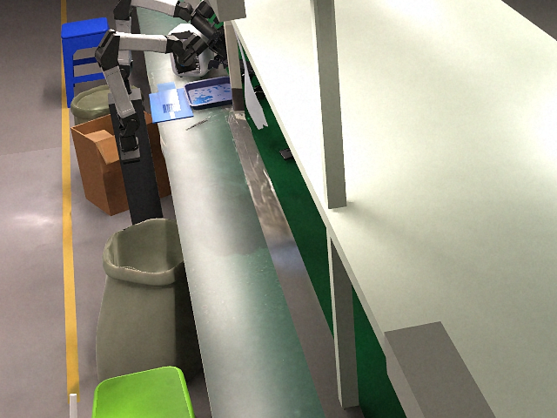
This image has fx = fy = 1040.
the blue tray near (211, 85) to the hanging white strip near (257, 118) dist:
0.67 m
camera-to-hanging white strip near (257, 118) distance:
3.83 m
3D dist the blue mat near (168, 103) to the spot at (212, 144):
0.51 m
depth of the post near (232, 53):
4.03 m
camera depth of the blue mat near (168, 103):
4.31 m
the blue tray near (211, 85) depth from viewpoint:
4.44 m
